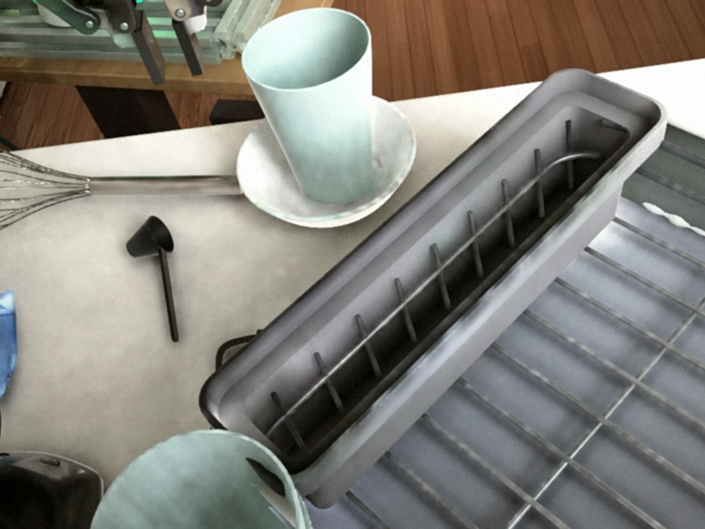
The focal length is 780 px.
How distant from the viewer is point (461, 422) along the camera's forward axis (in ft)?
1.469

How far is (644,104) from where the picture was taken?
443 millimetres

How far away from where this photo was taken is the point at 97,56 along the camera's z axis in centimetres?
99.6

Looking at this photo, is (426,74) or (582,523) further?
(426,74)

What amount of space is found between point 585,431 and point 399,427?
0.339ft

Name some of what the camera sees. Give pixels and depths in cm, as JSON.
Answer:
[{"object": "mint cup", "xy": [298, 77], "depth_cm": 58.3}, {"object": "steel whisk", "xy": [206, 185], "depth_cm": 62.6}, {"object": "black measuring scoop", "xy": [142, 243], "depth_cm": 59.1}]

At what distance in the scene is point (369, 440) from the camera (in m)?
0.397

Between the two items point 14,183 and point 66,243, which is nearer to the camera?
point 66,243

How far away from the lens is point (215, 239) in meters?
0.610

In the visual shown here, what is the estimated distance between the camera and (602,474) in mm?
417

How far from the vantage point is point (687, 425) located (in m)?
0.427

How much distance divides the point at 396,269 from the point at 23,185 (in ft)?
1.377

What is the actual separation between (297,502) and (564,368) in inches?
8.25

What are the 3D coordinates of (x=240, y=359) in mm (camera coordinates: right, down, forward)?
(-54, 46, 380)

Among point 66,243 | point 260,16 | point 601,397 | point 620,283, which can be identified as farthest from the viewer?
point 260,16

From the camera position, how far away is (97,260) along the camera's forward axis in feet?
2.023

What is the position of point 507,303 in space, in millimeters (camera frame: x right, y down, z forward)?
(86, 22, 437)

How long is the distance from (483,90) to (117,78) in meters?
0.533
